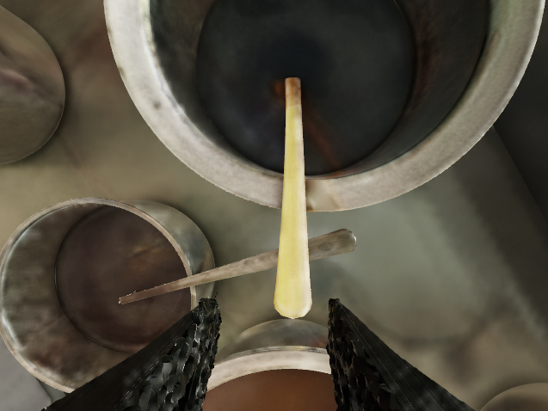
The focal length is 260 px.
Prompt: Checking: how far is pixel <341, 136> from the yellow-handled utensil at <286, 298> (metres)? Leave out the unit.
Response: 0.178

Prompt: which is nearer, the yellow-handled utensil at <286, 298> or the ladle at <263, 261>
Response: yellow-handled utensil

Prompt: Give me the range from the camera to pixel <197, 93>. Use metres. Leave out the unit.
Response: 0.248

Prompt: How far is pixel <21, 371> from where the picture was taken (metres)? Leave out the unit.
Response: 0.686

